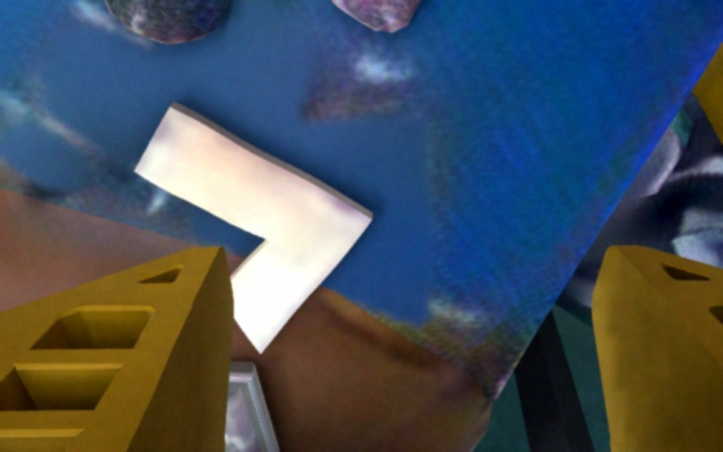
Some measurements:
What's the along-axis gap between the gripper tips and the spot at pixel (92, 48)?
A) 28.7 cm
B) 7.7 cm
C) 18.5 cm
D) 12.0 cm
D) 12.0 cm

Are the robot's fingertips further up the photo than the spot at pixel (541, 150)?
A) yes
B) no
B) no

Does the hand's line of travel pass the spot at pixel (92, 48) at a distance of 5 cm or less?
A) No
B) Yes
A) No

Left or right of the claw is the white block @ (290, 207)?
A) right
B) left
B) left

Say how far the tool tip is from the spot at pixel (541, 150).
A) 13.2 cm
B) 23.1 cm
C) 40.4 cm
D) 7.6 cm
A) 13.2 cm

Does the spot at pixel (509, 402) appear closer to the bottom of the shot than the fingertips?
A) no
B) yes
B) yes

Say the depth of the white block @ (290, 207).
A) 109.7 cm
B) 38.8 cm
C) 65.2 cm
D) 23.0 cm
D) 23.0 cm

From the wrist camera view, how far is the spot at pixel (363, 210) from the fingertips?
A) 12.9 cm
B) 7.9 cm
A) 12.9 cm

